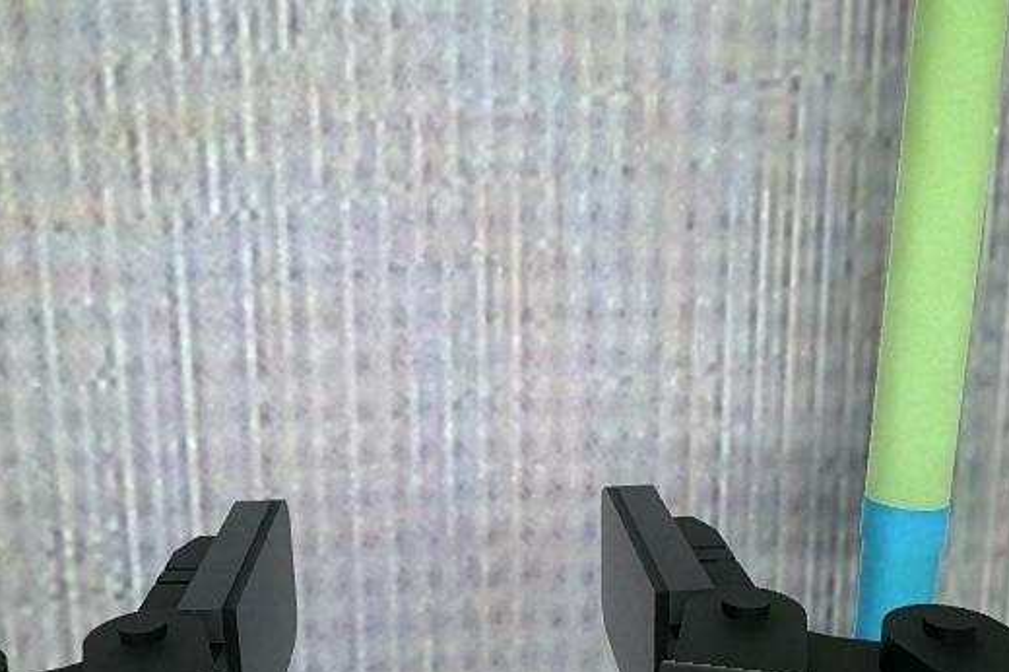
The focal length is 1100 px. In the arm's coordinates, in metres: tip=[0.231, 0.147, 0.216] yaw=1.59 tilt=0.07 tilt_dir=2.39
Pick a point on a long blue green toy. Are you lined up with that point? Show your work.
Long blue green toy: at (957, 204)
Going straight down, the gripper lands at: (418, 387)
Gap right in the picture ≈ 0.112 m
Gap up in the picture ≈ 0.043 m
Picture right, in the arm's axes = (cos(yaw), sin(yaw)) = (cos(1.59), sin(1.59)) = (-0.019, 1.000)
Picture up, in the arm's axes = (-sin(yaw), cos(yaw)) = (-1.000, -0.019)
Move = gap right · picture right + gap up · picture up = 0.112 · (-0.019, 1.000) + 0.043 · (-1.000, -0.019) = (-0.045, 0.111) m
New position = tip + move = (0.231, 0.147) + (-0.045, 0.111) = (0.186, 0.258) m
Length of the move = √((-0.045)² + 0.111²) = 0.120 m
Lined up (within 0.02 m)? 0.120 ≥ 0.02, so no
